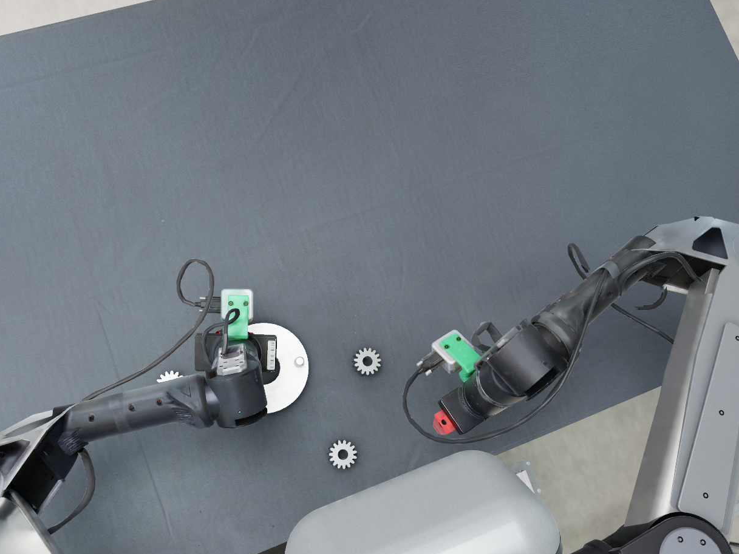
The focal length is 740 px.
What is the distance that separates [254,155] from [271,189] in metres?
0.063

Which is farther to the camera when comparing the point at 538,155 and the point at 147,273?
the point at 538,155

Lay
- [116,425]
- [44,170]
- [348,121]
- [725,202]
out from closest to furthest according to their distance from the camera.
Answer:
[116,425] < [44,170] < [348,121] < [725,202]

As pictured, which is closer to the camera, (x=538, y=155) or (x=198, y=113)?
(x=198, y=113)

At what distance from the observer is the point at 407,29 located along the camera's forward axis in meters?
1.287

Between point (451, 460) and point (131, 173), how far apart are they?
802 mm

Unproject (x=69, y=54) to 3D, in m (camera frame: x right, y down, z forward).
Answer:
(-0.479, -0.355, 1.173)

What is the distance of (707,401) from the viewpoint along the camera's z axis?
2.409ft

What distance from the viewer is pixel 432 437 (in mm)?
820

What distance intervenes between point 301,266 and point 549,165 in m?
0.470

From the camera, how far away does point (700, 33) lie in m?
1.394

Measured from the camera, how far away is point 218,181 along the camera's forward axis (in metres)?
1.174

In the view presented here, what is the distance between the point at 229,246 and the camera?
45.51 inches

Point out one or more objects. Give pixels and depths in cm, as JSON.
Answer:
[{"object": "metal gear", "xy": [370, 369], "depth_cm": 113.0}]

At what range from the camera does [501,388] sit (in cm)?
80.4

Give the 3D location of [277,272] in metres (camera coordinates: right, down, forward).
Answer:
(-0.145, -0.007, 1.161)

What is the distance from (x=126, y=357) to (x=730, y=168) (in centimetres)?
109.7

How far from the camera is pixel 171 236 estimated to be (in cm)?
114.3
